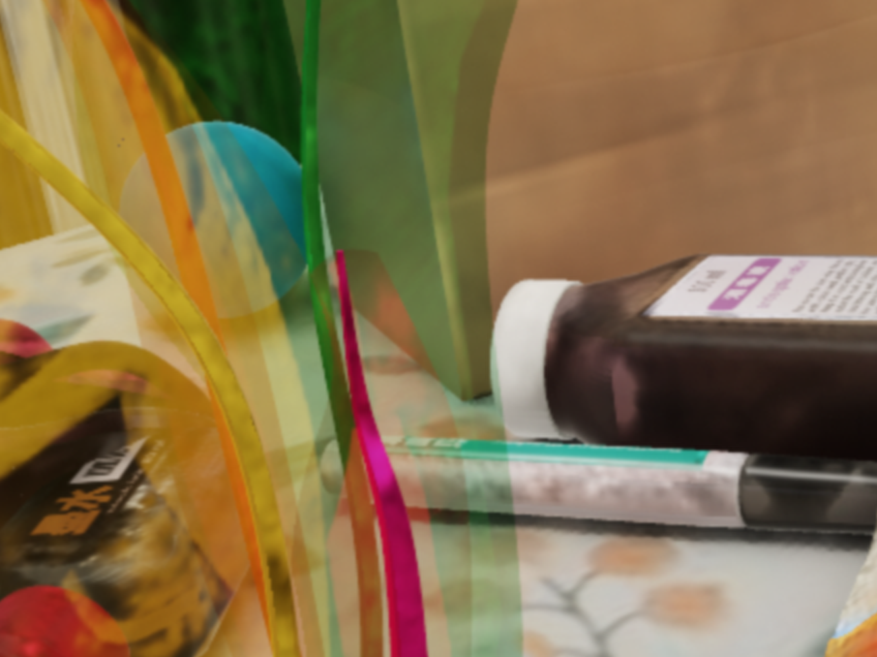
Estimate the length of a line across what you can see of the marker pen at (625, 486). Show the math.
Real size ≈ 1.6 cm
Edge pixels: (624, 520), (627, 446)
Size in pixels = √((627 − 624)² + (520 − 446)²) = 74 px
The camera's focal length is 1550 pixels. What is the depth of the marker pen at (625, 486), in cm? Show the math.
Distance = focal length × real size ÷ size in pixels = 1550 × 1.6 ÷ 74 = 33.5 cm
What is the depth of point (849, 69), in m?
0.430
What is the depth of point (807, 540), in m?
0.323
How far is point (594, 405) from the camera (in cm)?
34.8
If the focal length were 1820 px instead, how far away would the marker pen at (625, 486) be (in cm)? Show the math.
Distance = focal length × real size ÷ size in pixels = 1820 × 1.6 ÷ 74 = 39.4 cm
